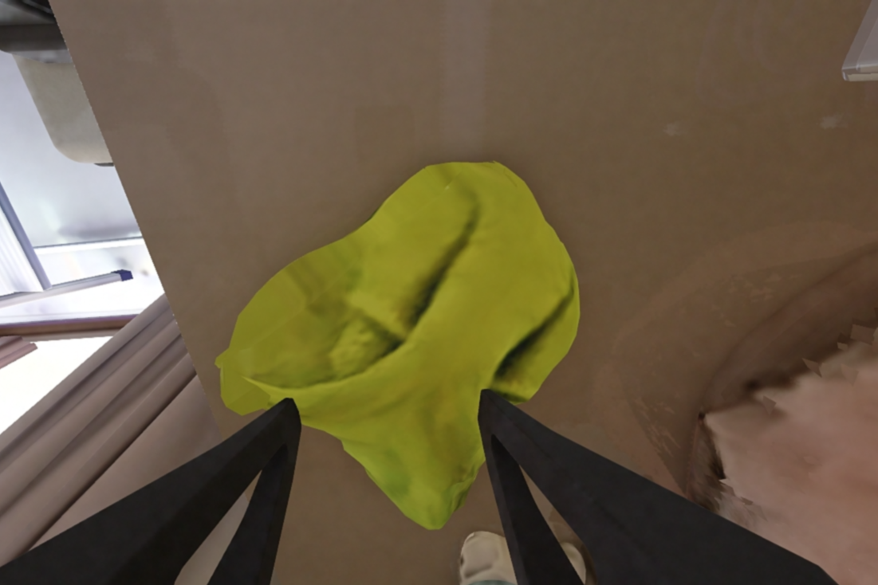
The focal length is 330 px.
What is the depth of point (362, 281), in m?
0.096
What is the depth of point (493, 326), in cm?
11.0
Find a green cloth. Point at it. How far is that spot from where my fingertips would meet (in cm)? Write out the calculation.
Where the fingertips would meet: at (389, 408), depth ≈ 11.2 cm
Green cloth: at (439, 284), depth ≈ 10.5 cm
Ahead = object depth − fingertip depth = 10.5 − 11.2 = -0.7 cm
Right of the fingertips ≈ 1.6 cm
Down from the fingertips ≈ -4.1 cm
Total distance = √(ahead² + right² + down²) = √((-0.7)² + 1.6² + (-4.1)²) = 4.5 cm
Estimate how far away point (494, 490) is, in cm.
9.8
